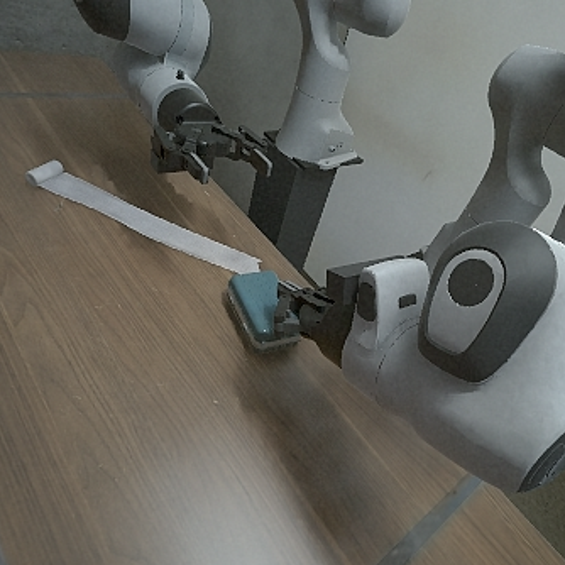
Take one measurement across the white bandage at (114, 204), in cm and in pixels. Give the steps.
Real span ≈ 38.0 cm
Opposite edges: (35, 169), (258, 268)
Span in pixels = √((258 - 35)² + (268 - 169)²) = 244 px
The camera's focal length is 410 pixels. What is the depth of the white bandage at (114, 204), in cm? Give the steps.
Depth = focal length · real span / span in pixels = 410 · 38.0 / 244 = 63.9 cm
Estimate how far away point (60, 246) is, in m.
0.577
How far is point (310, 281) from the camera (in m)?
2.036
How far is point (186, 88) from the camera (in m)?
0.570
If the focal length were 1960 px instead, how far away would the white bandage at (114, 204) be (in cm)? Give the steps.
Depth = focal length · real span / span in pixels = 1960 · 38.0 / 244 = 305.2 cm
